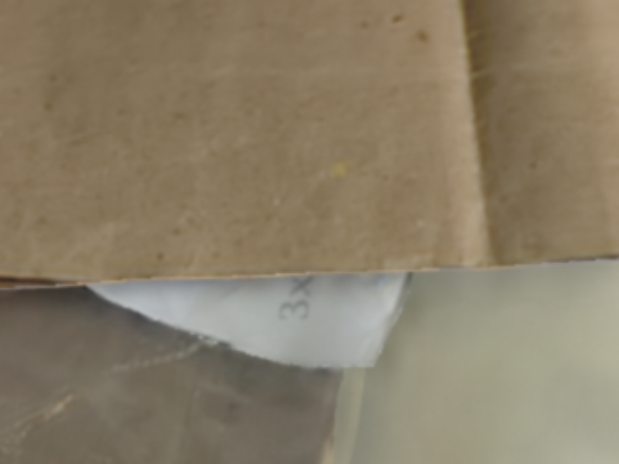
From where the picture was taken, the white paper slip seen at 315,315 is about 43cm away.
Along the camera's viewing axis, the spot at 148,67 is 46cm out.
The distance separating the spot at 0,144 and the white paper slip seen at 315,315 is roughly 12cm.
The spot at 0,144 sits 44cm from the camera.
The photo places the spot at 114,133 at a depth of 45cm.
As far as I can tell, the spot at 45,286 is 43cm from the camera.
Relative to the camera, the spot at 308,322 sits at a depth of 43cm.
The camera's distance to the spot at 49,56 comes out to 46cm.
